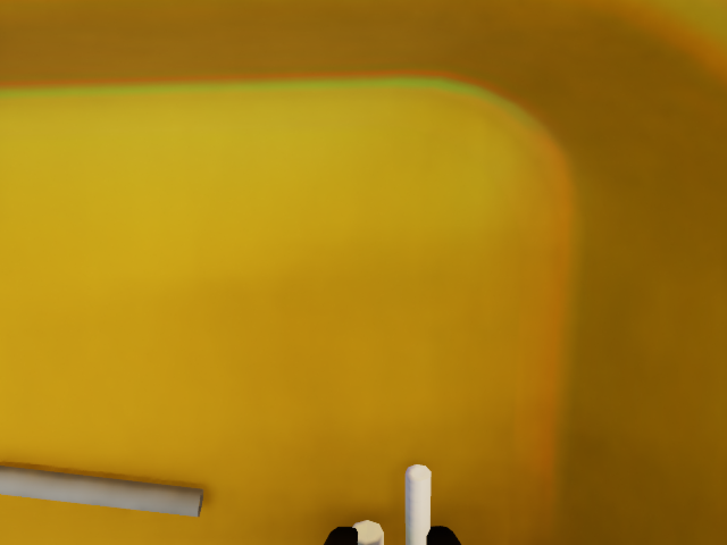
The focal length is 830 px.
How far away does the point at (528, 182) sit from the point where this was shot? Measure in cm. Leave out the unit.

8.2

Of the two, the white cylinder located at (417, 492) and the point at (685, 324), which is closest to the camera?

point at (685, 324)

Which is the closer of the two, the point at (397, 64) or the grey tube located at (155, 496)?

point at (397, 64)

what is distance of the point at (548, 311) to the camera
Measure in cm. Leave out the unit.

8.8

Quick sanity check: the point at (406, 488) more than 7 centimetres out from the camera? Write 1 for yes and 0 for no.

1

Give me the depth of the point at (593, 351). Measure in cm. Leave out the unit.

8.4

